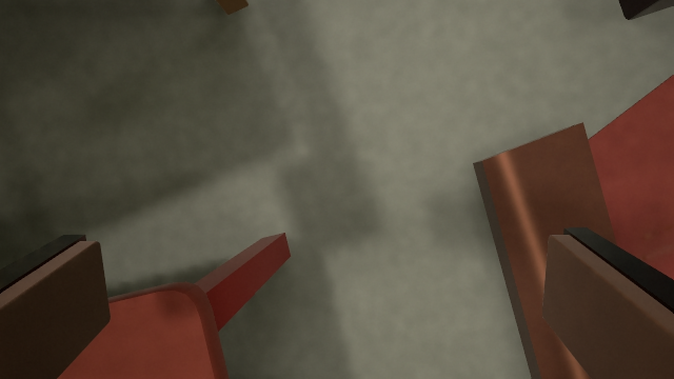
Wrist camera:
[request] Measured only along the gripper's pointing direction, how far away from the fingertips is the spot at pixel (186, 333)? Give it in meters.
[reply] 0.27
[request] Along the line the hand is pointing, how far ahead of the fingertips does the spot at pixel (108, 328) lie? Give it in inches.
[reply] 11
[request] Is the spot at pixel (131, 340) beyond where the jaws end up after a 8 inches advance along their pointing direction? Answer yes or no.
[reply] yes
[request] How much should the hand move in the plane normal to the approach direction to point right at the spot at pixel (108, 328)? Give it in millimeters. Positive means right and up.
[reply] -183, -167
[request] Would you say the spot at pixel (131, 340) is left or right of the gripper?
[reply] left
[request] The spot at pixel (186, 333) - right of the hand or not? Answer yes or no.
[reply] no
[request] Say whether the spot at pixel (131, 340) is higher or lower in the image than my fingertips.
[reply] lower
